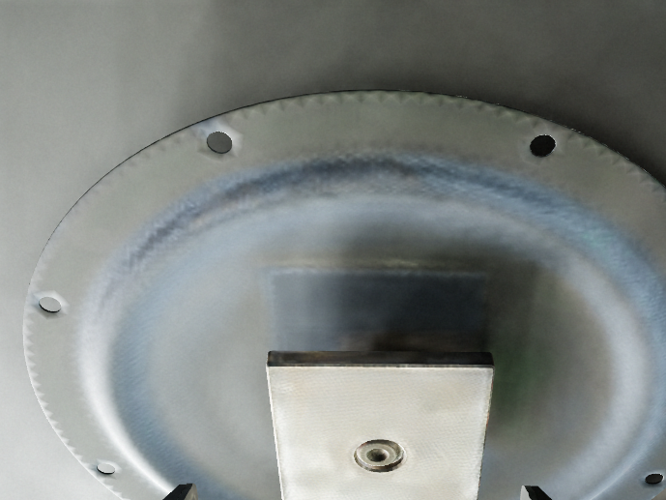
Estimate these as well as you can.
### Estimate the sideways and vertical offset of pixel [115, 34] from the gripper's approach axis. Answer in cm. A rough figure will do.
5 cm to the left and 8 cm up.

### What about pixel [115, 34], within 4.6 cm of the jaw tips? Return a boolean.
False

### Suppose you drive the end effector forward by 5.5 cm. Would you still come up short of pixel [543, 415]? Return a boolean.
False

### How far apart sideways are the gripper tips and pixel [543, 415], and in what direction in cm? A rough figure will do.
4 cm to the right.

